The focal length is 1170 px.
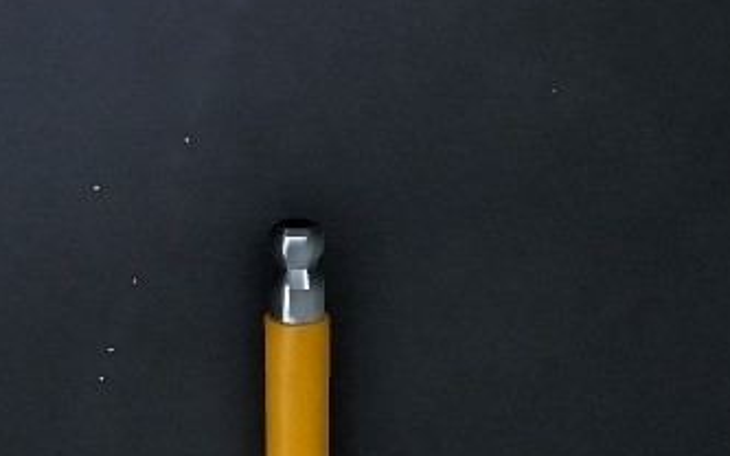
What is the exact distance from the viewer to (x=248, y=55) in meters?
0.133

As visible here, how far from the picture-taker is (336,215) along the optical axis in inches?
5.45

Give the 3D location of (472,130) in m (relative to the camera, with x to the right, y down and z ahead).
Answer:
(0.012, -0.011, 0.136)

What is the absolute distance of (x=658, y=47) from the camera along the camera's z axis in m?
0.135

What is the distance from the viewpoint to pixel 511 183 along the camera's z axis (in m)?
0.138

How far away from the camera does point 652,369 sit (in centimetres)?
14.6

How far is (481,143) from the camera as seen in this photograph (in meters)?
0.137

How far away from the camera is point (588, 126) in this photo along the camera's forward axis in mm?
137

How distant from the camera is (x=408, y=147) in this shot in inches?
5.38

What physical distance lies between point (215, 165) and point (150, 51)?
1.5 cm

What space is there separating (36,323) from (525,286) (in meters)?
0.060

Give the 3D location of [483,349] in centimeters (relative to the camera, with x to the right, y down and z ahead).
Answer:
(1.5, 1.5, 14.4)

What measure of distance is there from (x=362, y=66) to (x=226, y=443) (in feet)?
0.165

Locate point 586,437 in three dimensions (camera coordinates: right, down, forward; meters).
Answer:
(0.028, 0.027, 0.148)

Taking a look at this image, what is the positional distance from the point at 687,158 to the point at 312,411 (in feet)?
0.173

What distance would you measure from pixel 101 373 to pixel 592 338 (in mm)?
61

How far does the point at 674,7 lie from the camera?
0.133 meters
